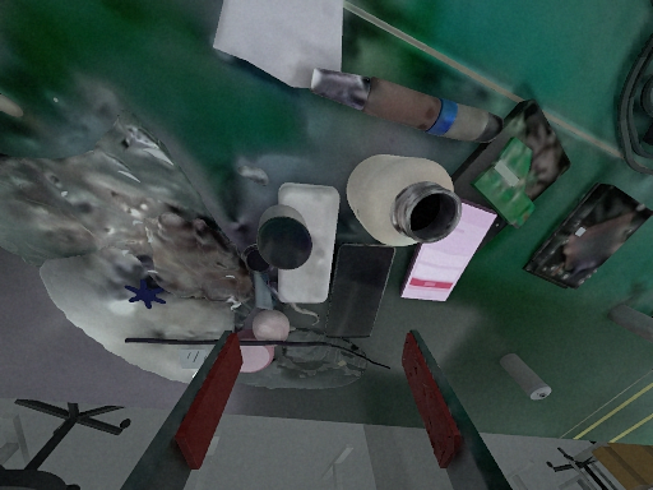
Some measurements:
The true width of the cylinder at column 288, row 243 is 4.8cm.
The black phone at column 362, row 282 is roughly 7.8cm across.
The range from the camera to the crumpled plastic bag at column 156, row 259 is 22.8cm.
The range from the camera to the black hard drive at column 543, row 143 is 23.2cm.
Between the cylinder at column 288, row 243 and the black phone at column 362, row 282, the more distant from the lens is the black phone.
